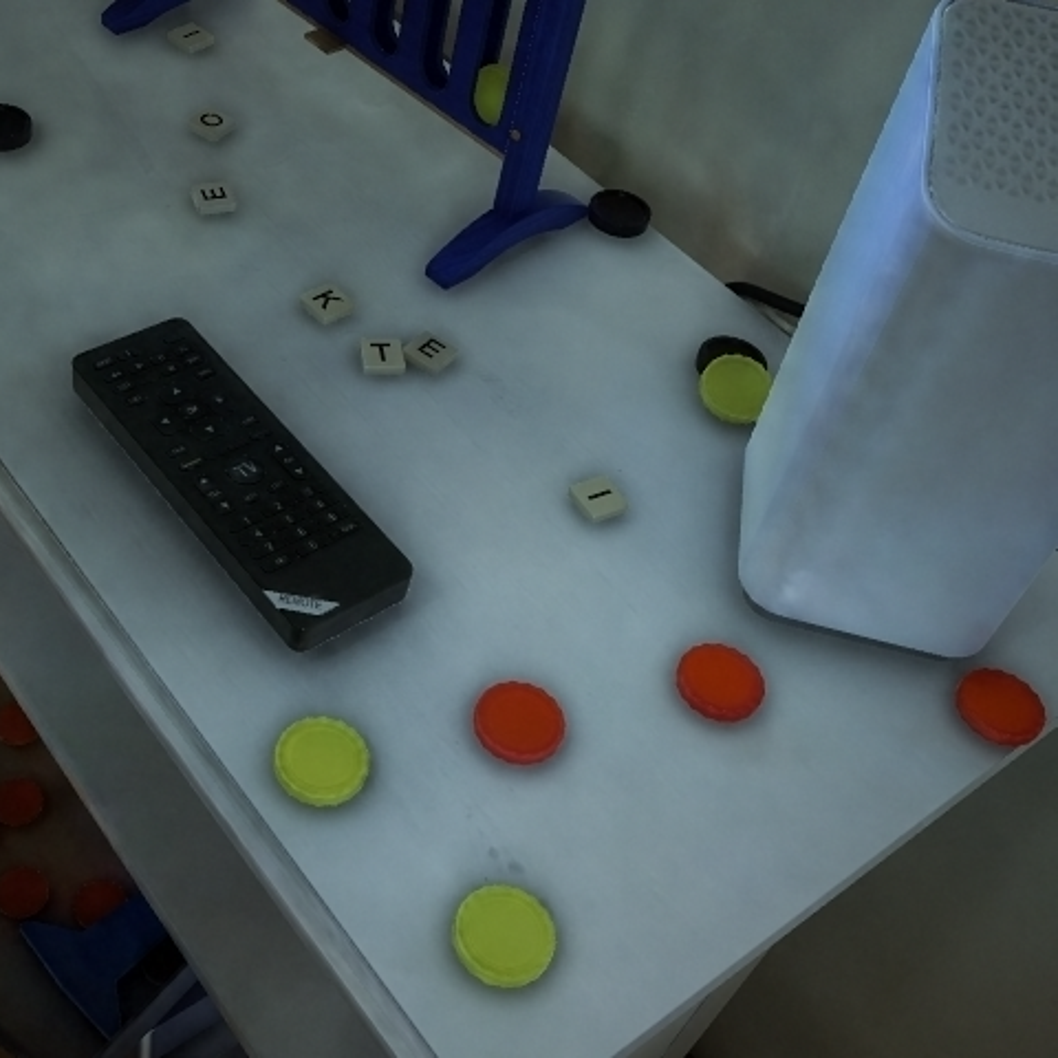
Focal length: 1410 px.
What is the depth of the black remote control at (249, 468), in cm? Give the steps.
Physical span ≈ 5.7 cm
Endpoints: (185, 526), (290, 432)
Apparent span = sqrt((290 - 185)^2 + (526 - 432)^2) = 141 px
Depth = focal length * physical span / apparent span = 1410 * 5.7 / 141 = 57.0 cm
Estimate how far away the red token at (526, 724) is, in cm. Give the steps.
Physical span ≈ 3.2 cm
Endpoints: (474, 714), (564, 732)
Apparent span = sqrt((564 - 474)^2 + (732 - 714)^2) = 92 px
Depth = focal length * physical span / apparent span = 1410 * 3.2 / 92 = 49.0 cm
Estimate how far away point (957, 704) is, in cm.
53.0
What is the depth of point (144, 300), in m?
0.630
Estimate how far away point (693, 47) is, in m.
0.715
